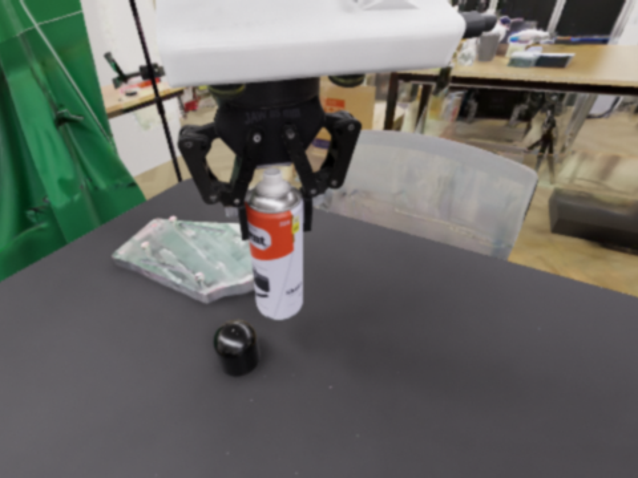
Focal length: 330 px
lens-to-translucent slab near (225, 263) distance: 52.4 centimetres
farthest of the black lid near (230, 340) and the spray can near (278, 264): the black lid
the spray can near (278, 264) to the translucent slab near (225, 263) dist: 24.3 centimetres
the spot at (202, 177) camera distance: 25.0 centimetres
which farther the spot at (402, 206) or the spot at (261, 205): the spot at (402, 206)
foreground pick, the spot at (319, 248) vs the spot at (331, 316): the spot at (331, 316)
